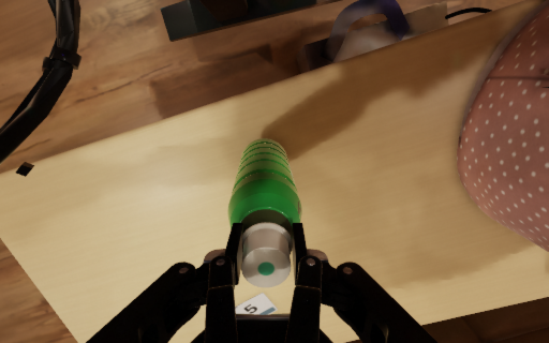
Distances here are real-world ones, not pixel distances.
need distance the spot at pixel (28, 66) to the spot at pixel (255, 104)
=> The straight-line distance between the spot at pixel (28, 66) and the spot at pixel (255, 104) is 0.825m.
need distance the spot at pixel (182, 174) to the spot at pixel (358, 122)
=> The straight-line distance between the spot at pixel (182, 174) and the spot at pixel (358, 122) is 0.271m.
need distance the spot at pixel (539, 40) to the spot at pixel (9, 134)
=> The straight-line distance between the spot at pixel (539, 40) and the spot at pixel (9, 134) is 0.440m.
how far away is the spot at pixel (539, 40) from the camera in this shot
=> Relative to the camera, the spot at pixel (539, 40) sits at a depth of 0.284m.
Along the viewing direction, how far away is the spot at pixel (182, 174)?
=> The distance from the camera to the spot at pixel (182, 174) is 0.396m.
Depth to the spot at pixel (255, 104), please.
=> In this image, the depth of the spot at pixel (255, 104) is roughly 0.364m.
